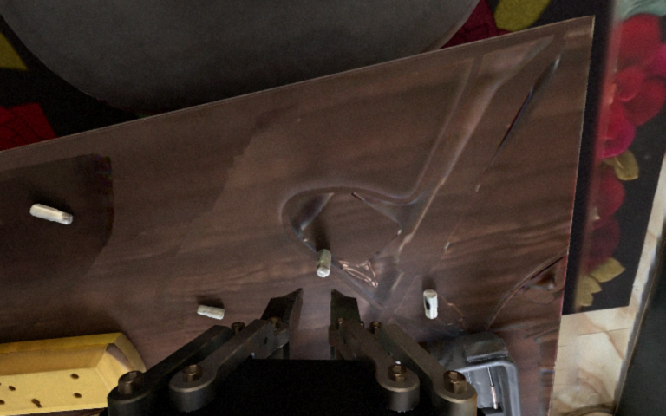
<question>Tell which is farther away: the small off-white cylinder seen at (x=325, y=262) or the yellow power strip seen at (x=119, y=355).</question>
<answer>yellow power strip</answer>
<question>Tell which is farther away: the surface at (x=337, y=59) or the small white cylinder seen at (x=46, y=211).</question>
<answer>surface at (x=337, y=59)</answer>
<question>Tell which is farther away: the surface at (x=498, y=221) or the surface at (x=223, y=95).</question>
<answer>surface at (x=223, y=95)</answer>
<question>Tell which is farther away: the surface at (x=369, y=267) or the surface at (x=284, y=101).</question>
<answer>surface at (x=369, y=267)</answer>
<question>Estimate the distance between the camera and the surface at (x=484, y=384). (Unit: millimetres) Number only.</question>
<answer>294</answer>
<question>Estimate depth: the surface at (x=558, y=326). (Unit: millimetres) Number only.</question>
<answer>273</answer>
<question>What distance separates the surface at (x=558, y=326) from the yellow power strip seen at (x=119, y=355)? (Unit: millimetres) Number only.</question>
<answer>359</answer>
